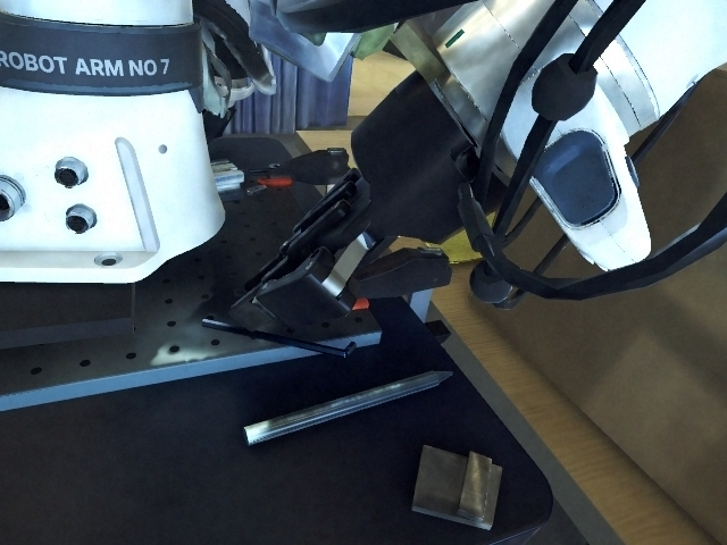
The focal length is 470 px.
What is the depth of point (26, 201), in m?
0.284
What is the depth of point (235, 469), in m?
0.246
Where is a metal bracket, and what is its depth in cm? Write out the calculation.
Pixel: (436, 492)
Edges: (417, 478), (498, 493)
Span in pixels = sqrt((498 - 417)^2 + (493 - 478)^2) = 82 px
Physical span: about 4.2 cm
Depth = focal length * physical span / span in pixels = 470 * 4.2 / 82 = 24.1 cm
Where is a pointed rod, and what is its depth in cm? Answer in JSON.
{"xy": [384, 395], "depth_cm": 28.7}
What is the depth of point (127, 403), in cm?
27.4
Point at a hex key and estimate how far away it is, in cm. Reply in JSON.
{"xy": [293, 342], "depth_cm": 30.6}
